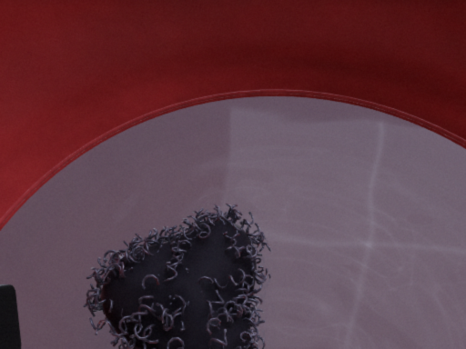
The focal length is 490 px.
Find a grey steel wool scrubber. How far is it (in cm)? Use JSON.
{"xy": [141, 301], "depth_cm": 17.4}
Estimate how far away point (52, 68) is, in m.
0.22
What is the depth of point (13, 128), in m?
0.22
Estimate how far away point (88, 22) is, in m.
0.22
